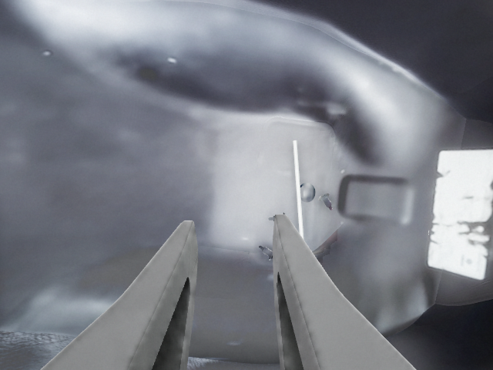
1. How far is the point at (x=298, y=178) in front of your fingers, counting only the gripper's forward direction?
7.3 in.
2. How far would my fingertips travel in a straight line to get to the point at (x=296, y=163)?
9.2 in.
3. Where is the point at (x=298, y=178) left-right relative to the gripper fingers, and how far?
2.2 in right.
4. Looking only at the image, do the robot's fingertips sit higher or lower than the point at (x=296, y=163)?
Lower.
